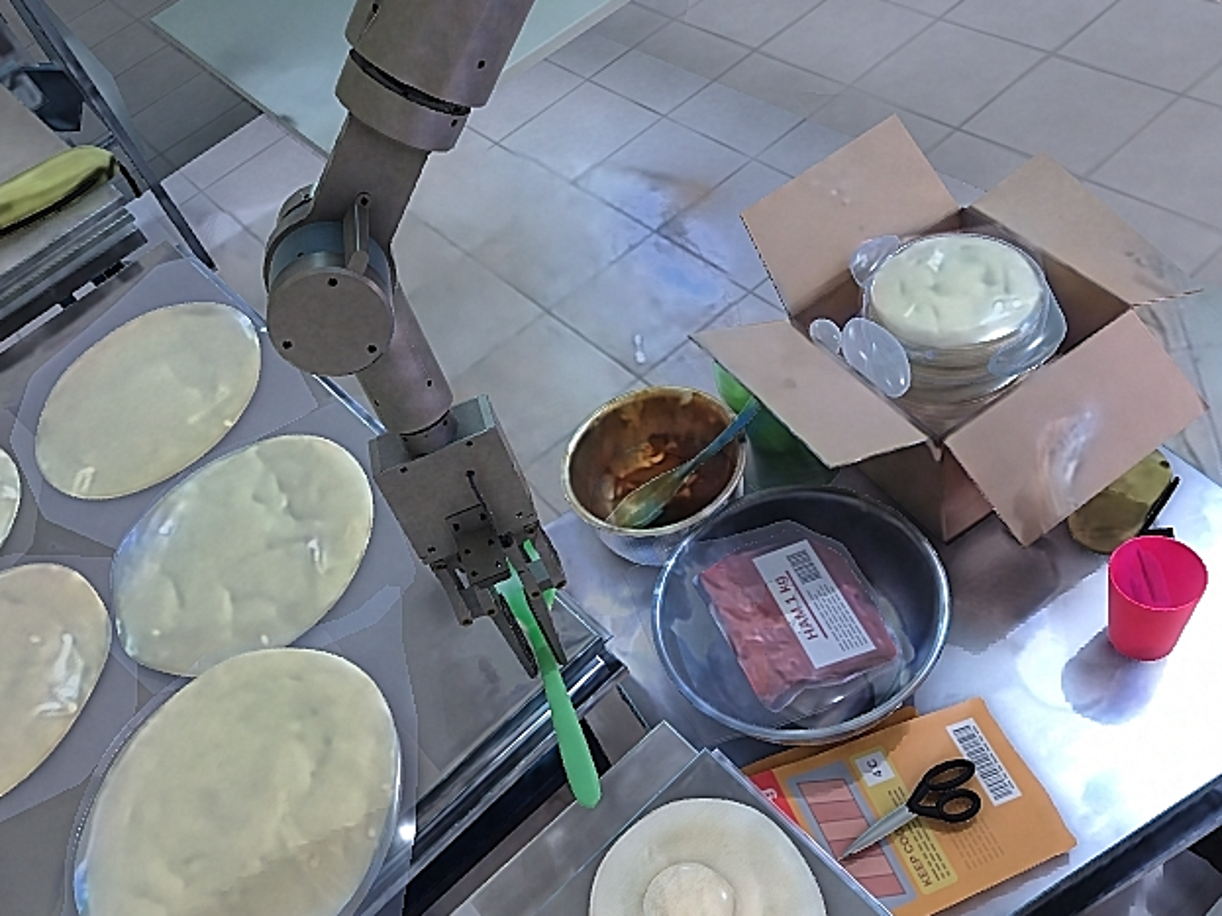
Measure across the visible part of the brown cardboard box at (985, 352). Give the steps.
Physical size ≈ 44.1 cm
Edges: (788, 181), (1124, 472)
Size in the image = √((1124 - 788)² + (472 - 181)²) = 444 px
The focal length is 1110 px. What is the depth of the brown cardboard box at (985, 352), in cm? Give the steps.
Distance = focal length × physical size / size in the image = 1110 × 44.1 / 444 = 110.2 cm
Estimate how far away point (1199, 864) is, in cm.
137.6
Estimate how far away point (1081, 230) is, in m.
1.076
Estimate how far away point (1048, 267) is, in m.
1.083
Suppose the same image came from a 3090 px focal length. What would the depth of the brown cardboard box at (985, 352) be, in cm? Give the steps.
Distance = focal length × physical size / size in the image = 3090 × 44.1 / 444 = 306.9 cm
